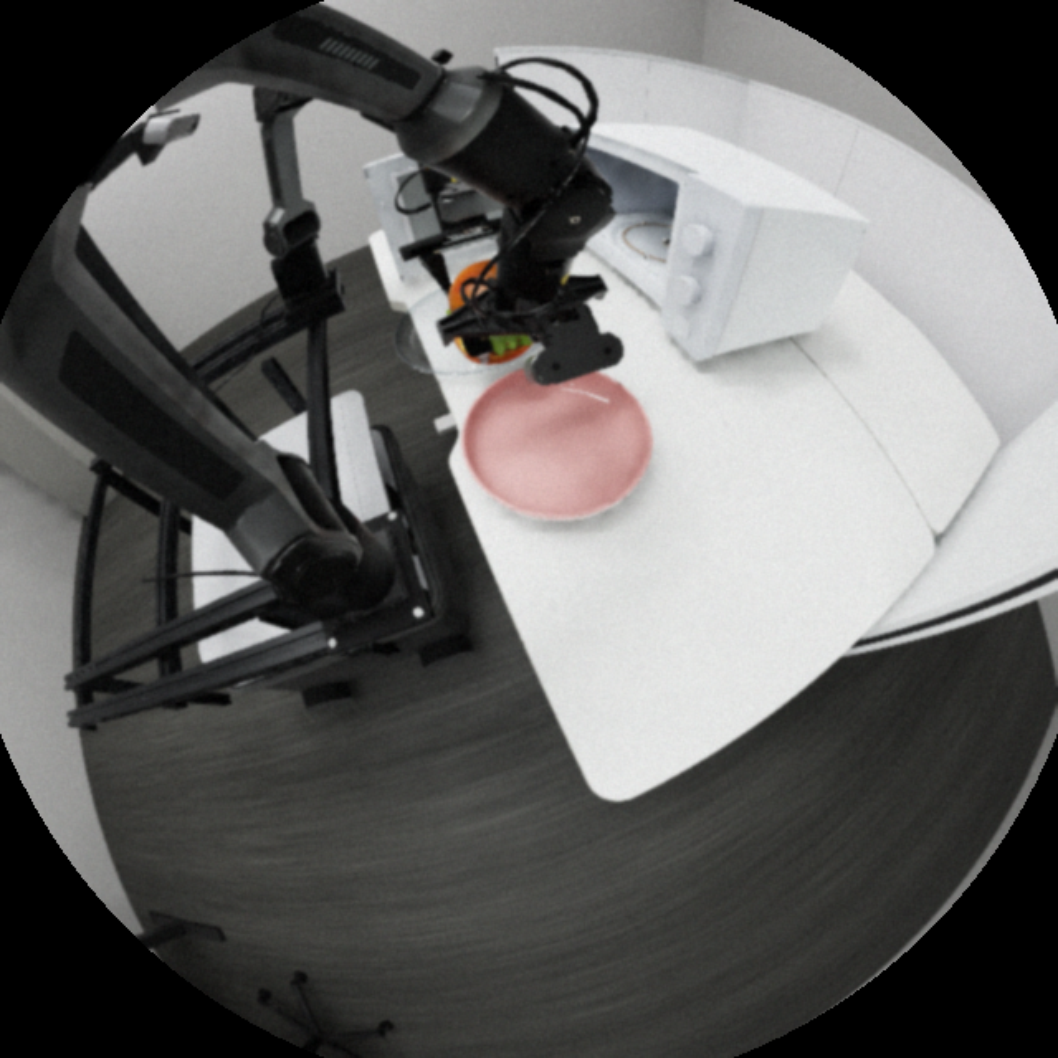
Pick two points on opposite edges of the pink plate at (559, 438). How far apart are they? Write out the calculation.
Physical span ~ 20.7 cm
Edges: (461, 443), (652, 447)
Span in pixels = sqrt((652 - 461)**2 + (447 - 443)**2) = 191 px
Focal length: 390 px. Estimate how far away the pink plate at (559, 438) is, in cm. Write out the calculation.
Distance from the camera = focal length * physical span / span in pixels = 390 * 20.7 / 191 = 42.3 cm
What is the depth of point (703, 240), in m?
0.308
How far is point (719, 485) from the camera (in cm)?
40.8
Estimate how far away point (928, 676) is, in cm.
87.5
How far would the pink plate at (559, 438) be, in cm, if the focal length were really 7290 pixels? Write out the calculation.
Distance from the camera = focal length * physical span / span in pixels = 7290 * 20.7 / 191 = 790.1 cm
